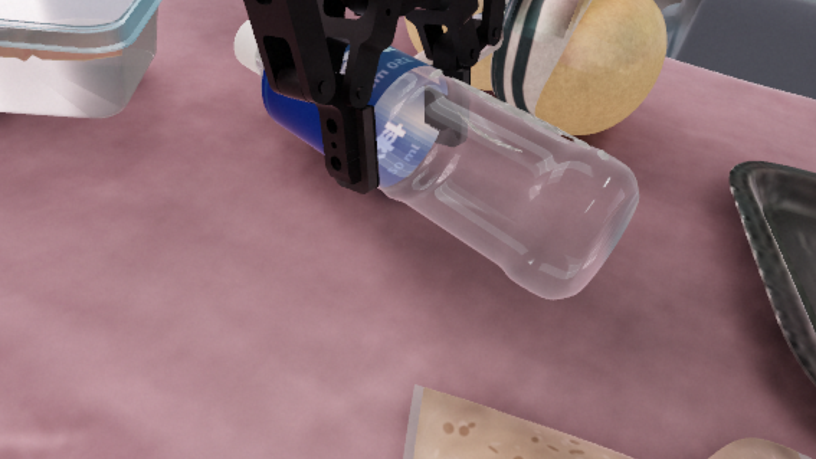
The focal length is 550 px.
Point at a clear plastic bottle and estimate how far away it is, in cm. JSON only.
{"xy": [572, 194], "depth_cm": 18.3}
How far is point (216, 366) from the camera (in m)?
0.181
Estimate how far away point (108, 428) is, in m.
0.160
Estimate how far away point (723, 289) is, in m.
0.248
